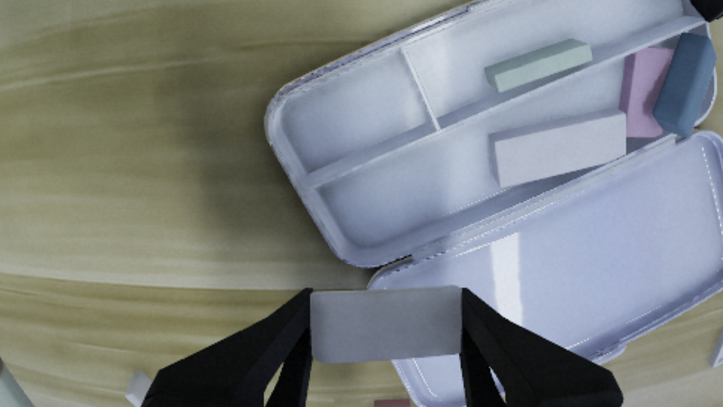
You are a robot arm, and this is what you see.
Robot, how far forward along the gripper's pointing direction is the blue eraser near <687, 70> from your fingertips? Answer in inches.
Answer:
1.5 inches in the pointing direction.
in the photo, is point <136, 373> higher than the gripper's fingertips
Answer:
Nope.
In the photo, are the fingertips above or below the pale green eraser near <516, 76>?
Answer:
The fingertips appear below the pale green eraser near <516, 76> in the photo.
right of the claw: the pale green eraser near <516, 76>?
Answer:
Yep
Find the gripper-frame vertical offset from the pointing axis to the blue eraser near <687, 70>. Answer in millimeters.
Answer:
It's 81 millimeters up.
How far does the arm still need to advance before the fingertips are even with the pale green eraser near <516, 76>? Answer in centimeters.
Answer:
I'd say 4.1 centimeters.
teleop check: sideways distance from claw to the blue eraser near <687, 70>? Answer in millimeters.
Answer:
About 130 millimeters to the right, I think.
